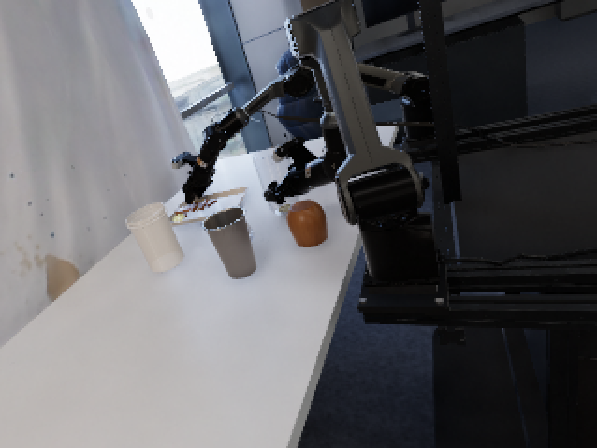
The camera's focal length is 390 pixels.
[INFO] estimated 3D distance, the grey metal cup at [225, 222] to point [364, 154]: 13.1 inches.
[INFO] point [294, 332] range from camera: 23.9 inches.
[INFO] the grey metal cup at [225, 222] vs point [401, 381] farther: Point [401, 381].
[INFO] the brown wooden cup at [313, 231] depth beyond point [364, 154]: 9.2 inches.
